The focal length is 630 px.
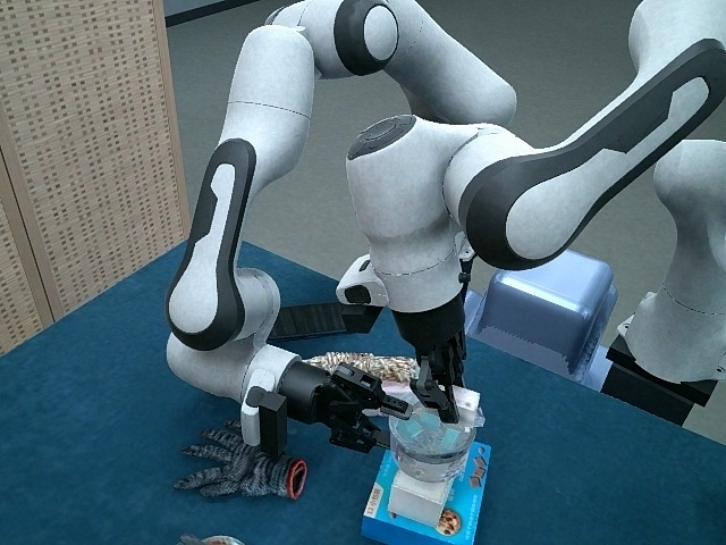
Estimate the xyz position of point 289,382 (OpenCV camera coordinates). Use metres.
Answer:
(-0.094, 0.140, 0.808)

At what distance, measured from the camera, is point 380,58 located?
0.835 m

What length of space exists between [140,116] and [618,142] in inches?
55.91

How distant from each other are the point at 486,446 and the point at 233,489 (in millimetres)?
351

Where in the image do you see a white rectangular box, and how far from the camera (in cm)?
(425, 500), 75.3 cm

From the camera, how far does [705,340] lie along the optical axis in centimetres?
100.6

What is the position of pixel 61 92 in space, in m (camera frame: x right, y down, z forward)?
(-0.685, -0.409, 1.433)

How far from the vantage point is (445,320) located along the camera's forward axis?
640 millimetres

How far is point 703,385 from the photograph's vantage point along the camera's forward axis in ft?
3.411

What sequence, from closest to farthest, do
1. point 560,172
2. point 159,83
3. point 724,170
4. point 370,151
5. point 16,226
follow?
point 560,172 → point 370,151 → point 724,170 → point 16,226 → point 159,83

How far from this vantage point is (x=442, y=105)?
3.475 feet

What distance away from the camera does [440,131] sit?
22.62 inches

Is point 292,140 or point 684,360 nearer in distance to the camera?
point 292,140

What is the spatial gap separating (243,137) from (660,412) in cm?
83.4

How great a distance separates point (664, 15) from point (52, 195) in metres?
1.398

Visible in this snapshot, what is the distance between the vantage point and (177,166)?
5.983ft

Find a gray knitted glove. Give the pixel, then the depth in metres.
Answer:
(284,475), 0.860 metres

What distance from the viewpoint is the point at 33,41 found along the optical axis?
1.334 m

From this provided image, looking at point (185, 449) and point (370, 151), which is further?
point (185, 449)

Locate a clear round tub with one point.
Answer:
(414, 467)
